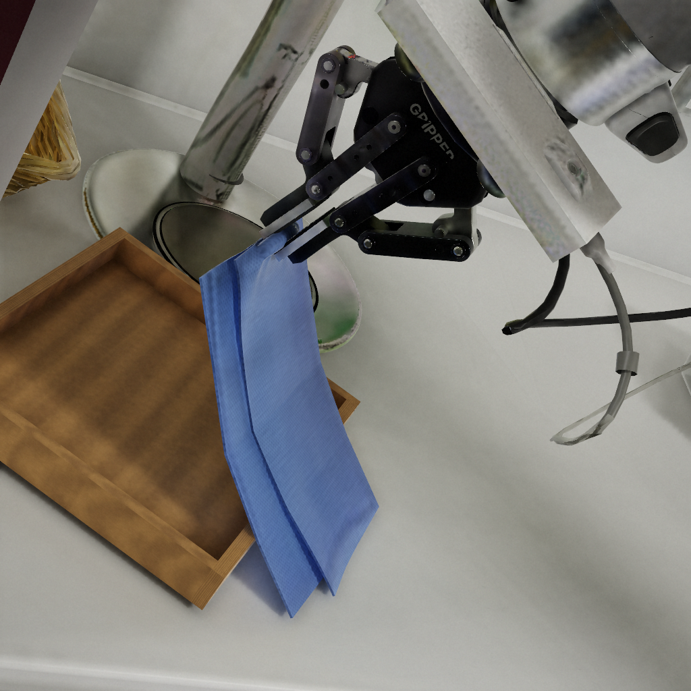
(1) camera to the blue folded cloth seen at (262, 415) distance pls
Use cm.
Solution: About 76.9 centimeters
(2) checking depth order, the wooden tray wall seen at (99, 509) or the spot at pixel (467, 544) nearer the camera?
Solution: The wooden tray wall seen at (99, 509)
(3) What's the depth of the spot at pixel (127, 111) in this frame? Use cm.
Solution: About 110.8 centimeters
